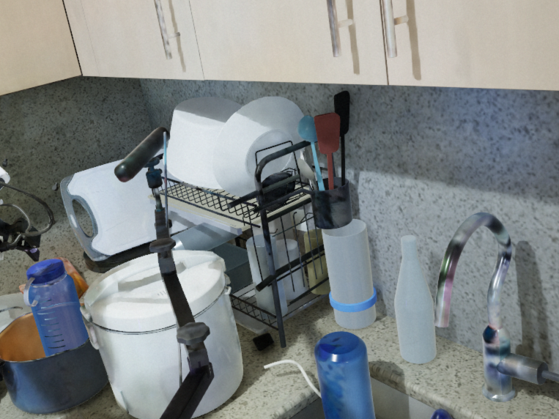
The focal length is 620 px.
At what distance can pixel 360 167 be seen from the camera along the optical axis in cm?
128.7

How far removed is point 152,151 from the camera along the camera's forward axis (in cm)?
103.0

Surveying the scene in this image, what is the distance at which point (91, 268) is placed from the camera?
1521mm

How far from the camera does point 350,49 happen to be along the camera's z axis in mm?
814

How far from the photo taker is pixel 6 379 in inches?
48.30

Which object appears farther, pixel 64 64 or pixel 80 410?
pixel 64 64

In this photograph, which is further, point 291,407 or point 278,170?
point 278,170

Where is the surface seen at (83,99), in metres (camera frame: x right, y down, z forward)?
(-0.563, -0.314, 1.755)

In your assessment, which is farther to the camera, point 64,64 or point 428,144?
point 64,64

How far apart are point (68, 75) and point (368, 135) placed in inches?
28.80

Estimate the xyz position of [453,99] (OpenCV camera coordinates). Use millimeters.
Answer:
(294, -187, 1063)

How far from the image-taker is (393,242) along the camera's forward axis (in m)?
1.29

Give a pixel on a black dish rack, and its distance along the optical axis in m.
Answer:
(245, 310), 1.446 m

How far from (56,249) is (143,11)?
0.88m

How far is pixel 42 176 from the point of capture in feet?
5.63

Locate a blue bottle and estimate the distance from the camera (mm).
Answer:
(349,380), 1071 mm

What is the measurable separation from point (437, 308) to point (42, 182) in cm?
122.5

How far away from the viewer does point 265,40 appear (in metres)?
0.93

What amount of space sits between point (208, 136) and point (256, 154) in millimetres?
140

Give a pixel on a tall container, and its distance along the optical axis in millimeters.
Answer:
(353, 268), 1298 millimeters
